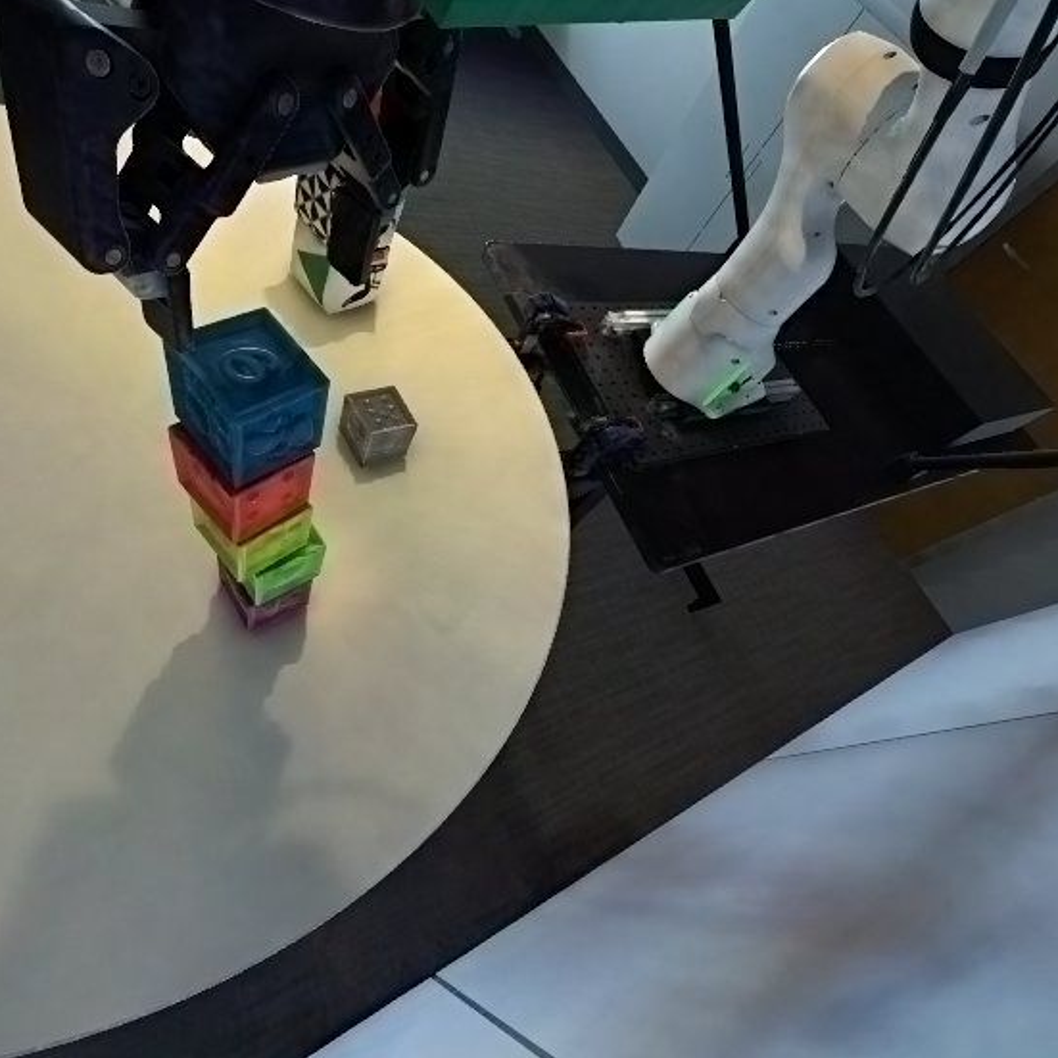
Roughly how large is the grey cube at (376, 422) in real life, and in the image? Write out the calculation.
Actual size ≈ 7.4 cm
Edge pixels: (368, 390), (387, 460)
Apparent size = √((387 − 368)² + (460 − 390)²) = 73 px
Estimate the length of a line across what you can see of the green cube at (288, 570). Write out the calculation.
Actual size ≈ 7.0 cm
Edge pixels: (253, 601), (324, 541)
Apparent size = √((324 − 253)² + (601 − 541)²) = 93 px
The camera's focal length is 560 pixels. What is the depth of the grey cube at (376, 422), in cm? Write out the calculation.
Depth = focal length × actual size / apparent size = 560 × 7.4 / 73 = 56.8 cm
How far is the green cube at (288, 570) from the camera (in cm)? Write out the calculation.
Depth = focal length × actual size / apparent size = 560 × 7.0 / 93 = 42.2 cm
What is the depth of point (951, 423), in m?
1.060
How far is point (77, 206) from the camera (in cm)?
14.4
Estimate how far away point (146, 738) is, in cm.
40.6
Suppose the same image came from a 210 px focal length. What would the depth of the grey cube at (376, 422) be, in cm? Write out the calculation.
Depth = focal length × actual size / apparent size = 210 × 7.4 / 73 = 21.3 cm
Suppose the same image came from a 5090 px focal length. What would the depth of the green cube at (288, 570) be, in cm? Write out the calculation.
Depth = focal length × actual size / apparent size = 5090 × 7.0 / 93 = 383.1 cm
